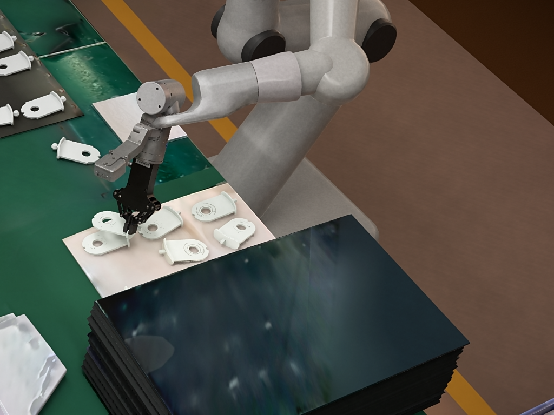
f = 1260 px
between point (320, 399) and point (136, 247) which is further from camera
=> Point (136, 247)
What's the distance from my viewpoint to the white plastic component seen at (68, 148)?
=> 257cm
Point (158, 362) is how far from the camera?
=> 198cm
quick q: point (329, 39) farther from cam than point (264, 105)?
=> No
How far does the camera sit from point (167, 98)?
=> 222cm
